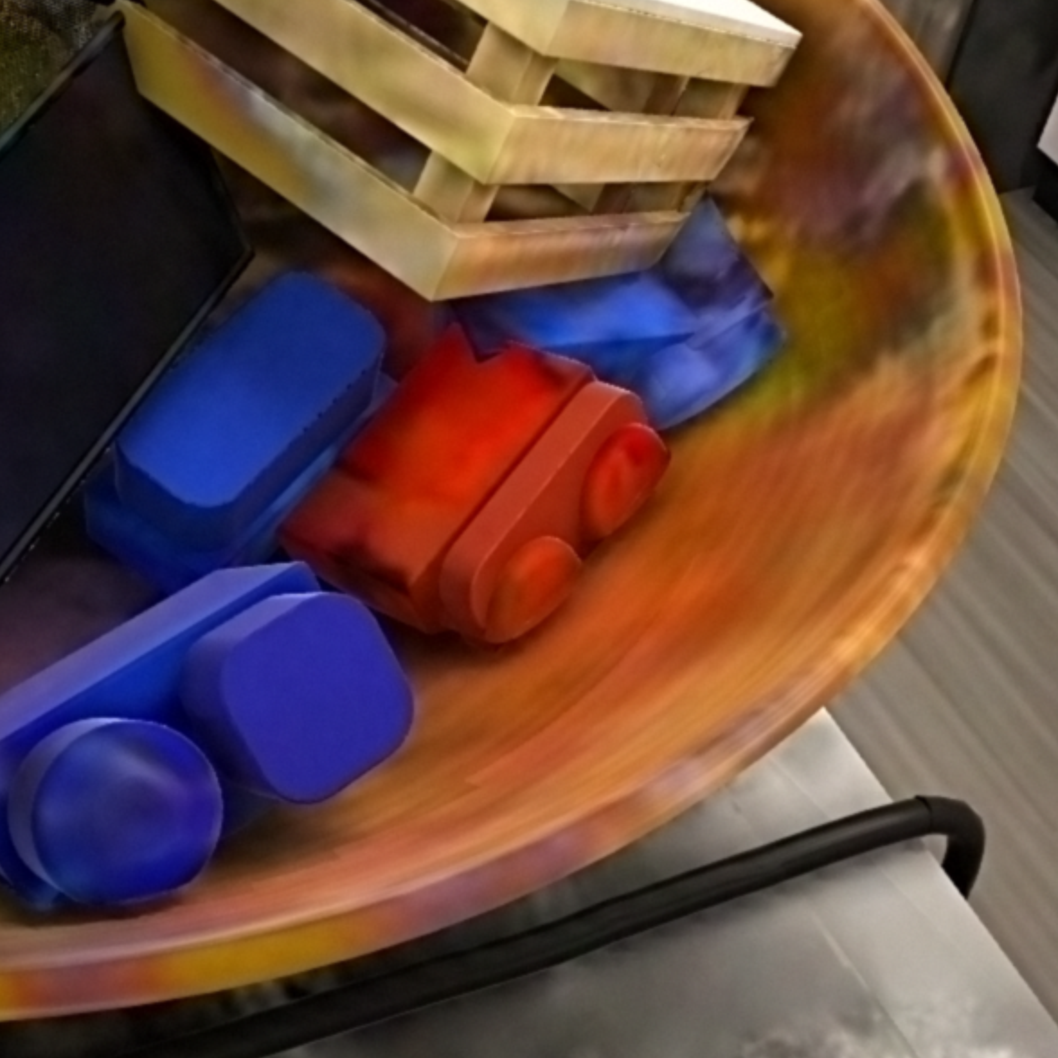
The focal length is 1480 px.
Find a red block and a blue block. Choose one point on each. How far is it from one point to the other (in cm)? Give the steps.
Red block: at (504, 468), depth ≈ 29.1 cm
Blue block: at (213, 416), depth ≈ 27.8 cm
Offset in the image plane ≈ 5.5 cm
Depth offset = 29.1 − 27.8 = 1.3 cm
Total distance = √(offset in the image plane² + depth offset²) = √(5.5² + 1.3²) = 5.7 cm
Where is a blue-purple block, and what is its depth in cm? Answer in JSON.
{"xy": [197, 722], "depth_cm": 22.3}
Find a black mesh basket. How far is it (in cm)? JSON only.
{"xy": [143, 213], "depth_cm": 27.2}
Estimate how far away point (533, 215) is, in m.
0.366
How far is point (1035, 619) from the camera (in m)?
1.671
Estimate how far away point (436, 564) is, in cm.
28.3
